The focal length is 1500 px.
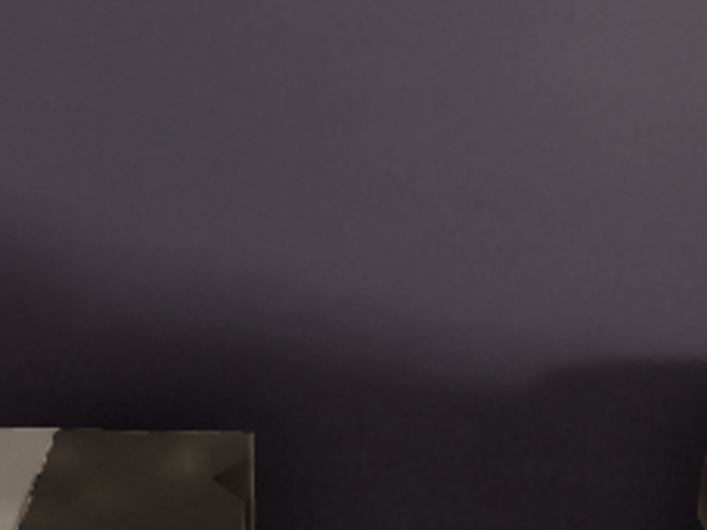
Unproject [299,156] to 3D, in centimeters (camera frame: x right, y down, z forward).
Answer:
(-0.3, -0.7, 9.0)

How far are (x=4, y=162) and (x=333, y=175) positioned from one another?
20mm

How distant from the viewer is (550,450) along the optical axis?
93 millimetres

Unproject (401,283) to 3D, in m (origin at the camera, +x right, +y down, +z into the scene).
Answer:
(0.003, 0.001, 0.092)

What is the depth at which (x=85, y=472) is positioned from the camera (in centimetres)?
6.8

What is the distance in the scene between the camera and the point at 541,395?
0.305ft

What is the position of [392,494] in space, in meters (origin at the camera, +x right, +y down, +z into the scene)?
(0.002, 0.014, 0.094)

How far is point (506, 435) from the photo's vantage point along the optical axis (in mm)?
93

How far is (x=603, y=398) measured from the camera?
0.093 meters

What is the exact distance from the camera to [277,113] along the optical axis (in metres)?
0.090

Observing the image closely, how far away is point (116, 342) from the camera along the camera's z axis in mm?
92

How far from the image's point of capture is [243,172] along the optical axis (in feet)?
0.297

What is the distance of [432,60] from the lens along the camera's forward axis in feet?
0.295
